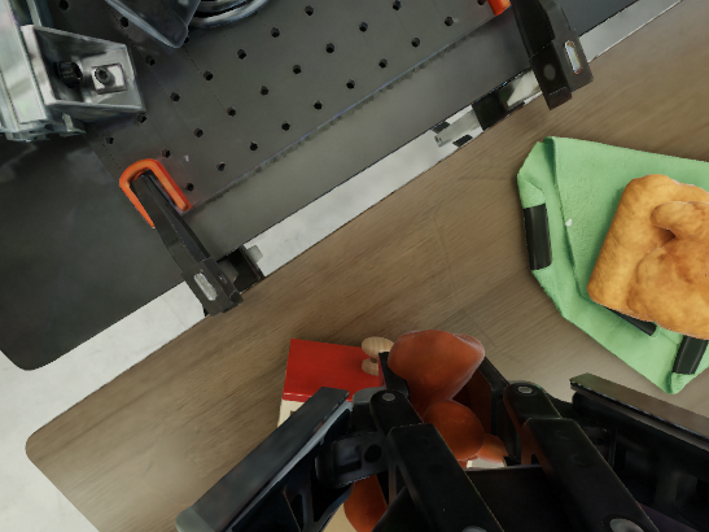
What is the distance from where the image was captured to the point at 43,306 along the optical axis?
0.887ft

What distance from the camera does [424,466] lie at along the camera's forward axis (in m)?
0.08

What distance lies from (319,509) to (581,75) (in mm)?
272

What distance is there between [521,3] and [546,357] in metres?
0.26

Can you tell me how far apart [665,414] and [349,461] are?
0.273 feet

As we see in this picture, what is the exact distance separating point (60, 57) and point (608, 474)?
307 mm

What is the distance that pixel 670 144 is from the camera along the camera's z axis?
1.031ft

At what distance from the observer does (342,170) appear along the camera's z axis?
281mm

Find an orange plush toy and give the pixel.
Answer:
(679,262)

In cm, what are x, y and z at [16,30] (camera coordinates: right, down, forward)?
(-17.5, -12.1, 20.3)

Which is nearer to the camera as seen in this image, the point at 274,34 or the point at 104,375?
the point at 274,34

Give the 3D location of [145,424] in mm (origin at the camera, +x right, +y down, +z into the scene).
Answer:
(-163, 124, 298)

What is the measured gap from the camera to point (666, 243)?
273mm

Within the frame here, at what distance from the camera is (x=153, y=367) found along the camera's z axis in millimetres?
293

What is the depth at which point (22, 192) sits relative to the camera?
0.852 feet

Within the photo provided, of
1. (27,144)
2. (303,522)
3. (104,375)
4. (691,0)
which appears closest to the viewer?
(303,522)

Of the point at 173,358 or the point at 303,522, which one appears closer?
the point at 303,522

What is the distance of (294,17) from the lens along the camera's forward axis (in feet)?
0.83
